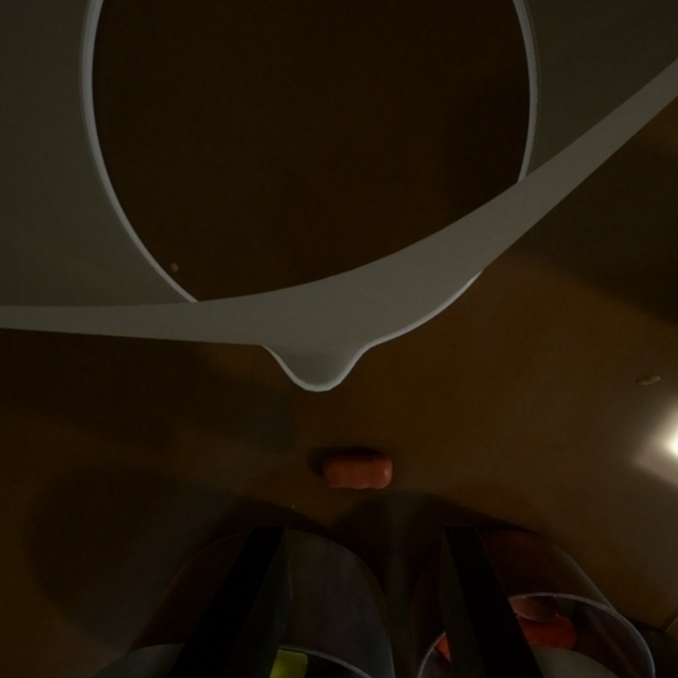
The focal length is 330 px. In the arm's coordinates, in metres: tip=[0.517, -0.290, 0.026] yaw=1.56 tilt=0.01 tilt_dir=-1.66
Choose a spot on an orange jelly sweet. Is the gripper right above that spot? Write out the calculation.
Orange jelly sweet: at (361, 465)
Where the gripper would land: (368, 482)
Gap right in the picture ≈ -0.003 m
Gap up in the picture ≈ 0.006 m
Picture right, in the arm's axes = (cos(yaw), sin(yaw)) = (cos(1.56), sin(1.56)) = (0.011, 1.000)
Picture up, in the arm's axes = (-sin(yaw), cos(yaw)) = (-1.000, 0.011)
Move = gap right × picture right + gap up × picture up = -0.003 × (0.011, 1.000) + 0.006 × (-1.000, 0.011) = (-0.006, -0.003) m
Target = tip + move = (0.517, -0.290) + (-0.006, -0.003) = (0.511, -0.293) m
Distance to move = √((-0.006)² + (-0.003)²) = 0.007 m
Lined up (within 0.02 m)? 0.007 < 0.02, so yes
